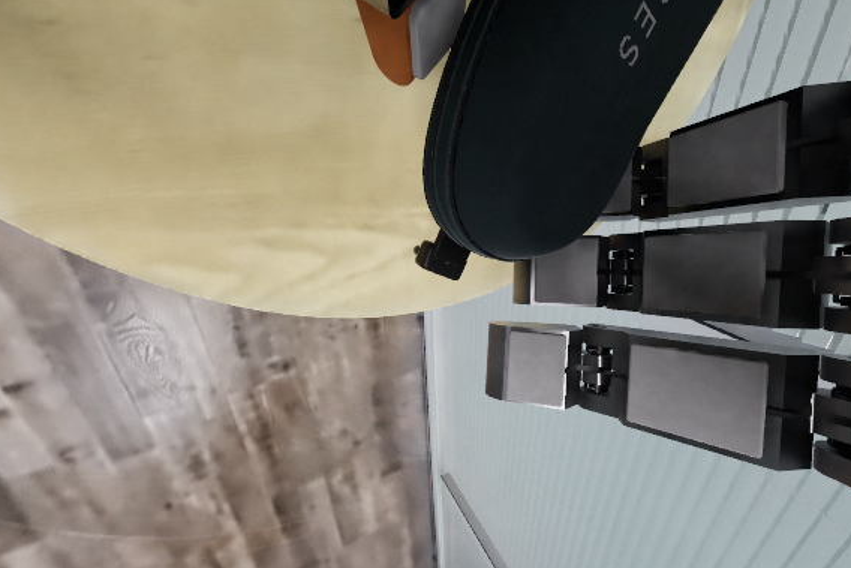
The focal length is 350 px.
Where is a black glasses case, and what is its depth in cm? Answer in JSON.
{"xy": [600, 60], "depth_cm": 9.3}
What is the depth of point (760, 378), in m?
0.095
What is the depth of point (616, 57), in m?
0.095
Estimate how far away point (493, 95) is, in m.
0.093
